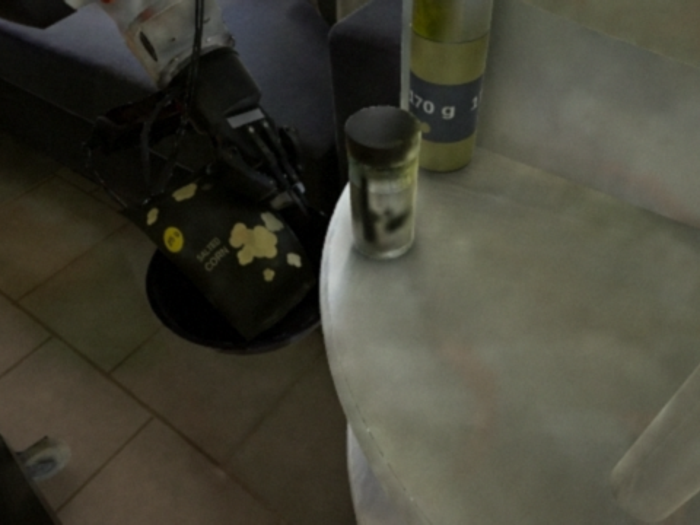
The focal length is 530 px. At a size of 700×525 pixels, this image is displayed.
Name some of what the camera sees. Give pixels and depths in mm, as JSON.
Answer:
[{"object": "small lidded container", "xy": [378, 234], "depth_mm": 343}, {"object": "cylindrical container", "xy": [445, 89], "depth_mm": 366}, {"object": "patterned packet", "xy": [241, 253], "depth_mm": 501}]

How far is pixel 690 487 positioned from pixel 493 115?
0.972 ft

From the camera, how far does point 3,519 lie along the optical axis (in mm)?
733

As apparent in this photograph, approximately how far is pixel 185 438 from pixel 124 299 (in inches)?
14.37

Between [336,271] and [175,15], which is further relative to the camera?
[175,15]

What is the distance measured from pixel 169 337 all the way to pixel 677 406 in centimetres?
100.8

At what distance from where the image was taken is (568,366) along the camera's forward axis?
29.8 centimetres

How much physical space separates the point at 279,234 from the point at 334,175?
0.925 feet

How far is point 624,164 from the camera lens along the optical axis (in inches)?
14.59

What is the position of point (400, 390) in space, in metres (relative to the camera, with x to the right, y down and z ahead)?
(0.029, 0.072, 0.296)

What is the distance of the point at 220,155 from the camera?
1.572ft

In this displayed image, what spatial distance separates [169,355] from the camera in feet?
3.43

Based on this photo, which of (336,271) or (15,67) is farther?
(15,67)

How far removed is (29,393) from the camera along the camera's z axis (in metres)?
1.01

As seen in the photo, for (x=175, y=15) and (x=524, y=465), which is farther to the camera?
(x=175, y=15)

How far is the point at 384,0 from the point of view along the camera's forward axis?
0.67 m

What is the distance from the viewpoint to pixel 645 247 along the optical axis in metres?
0.36

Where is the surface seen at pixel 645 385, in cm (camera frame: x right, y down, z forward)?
(16.6, 6.9, 28.7)
